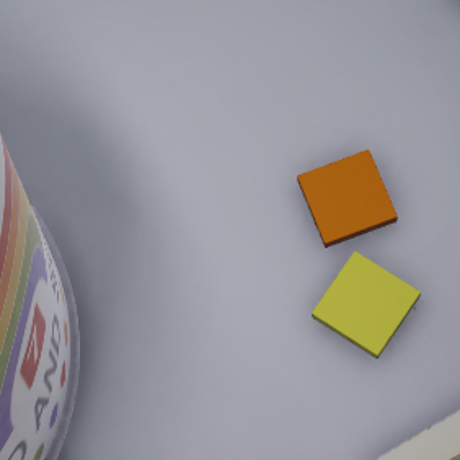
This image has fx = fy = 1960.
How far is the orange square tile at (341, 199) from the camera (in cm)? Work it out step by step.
Physical size ≈ 2.7 cm
Endpoints: (310, 212), (384, 184)
Size in the image = sqrt((384 - 310)^2 + (212 - 184)^2) = 79 px
Distance from the camera = focal length * physical size / size in the image = 1960 * 2.7 / 79 = 67.0 cm
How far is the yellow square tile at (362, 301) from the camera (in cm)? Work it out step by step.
Physical size ≈ 2.6 cm
Endpoints: (333, 282), (399, 327)
Size in the image = sqrt((399 - 333)^2 + (327 - 282)^2) = 80 px
Distance from the camera = focal length * physical size / size in the image = 1960 * 2.6 / 80 = 63.7 cm
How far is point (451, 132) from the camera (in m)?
0.660
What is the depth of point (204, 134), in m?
0.668
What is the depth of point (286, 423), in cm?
63.3
